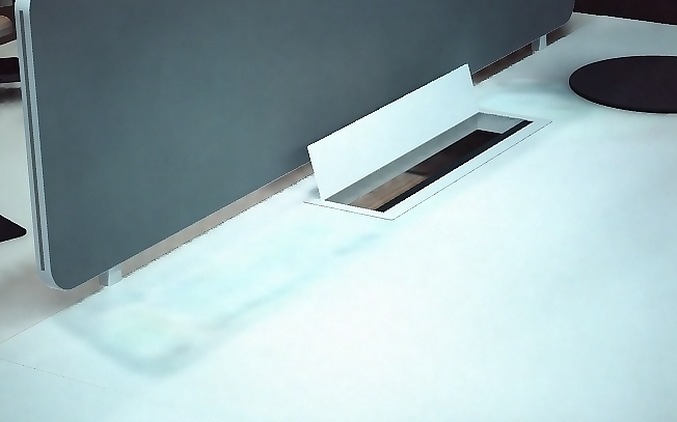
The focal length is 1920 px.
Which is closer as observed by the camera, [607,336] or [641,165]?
[607,336]

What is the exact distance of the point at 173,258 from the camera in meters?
2.034

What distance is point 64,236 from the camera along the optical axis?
188.6 centimetres

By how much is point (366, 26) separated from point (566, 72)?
43.9 cm

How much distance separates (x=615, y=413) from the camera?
66.26 inches

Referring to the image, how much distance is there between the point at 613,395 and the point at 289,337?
1.055ft

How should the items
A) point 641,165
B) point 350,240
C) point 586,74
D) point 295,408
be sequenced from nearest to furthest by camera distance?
point 295,408 → point 350,240 → point 641,165 → point 586,74

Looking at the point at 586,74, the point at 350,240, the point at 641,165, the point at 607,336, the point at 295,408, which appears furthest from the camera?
the point at 586,74

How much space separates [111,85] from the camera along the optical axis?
190.9 cm

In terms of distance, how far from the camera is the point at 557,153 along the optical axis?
2330 millimetres

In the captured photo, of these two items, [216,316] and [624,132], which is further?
[624,132]

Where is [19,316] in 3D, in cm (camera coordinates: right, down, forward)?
(-31.5, 10.5, 189.8)

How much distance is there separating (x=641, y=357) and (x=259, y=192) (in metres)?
0.593

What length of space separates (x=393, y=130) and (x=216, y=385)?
650 millimetres

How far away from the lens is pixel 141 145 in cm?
196.9

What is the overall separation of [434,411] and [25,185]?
29.63 inches

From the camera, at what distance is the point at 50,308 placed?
191.6cm

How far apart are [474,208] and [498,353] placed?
382 mm

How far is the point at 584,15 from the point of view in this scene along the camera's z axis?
2934 mm

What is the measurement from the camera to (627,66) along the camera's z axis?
264.6 centimetres

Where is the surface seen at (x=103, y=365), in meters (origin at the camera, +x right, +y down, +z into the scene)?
(-0.219, 0.144, 1.790)

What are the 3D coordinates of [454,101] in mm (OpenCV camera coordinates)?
(147, -140, 2439)

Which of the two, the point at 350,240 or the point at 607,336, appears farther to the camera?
the point at 350,240
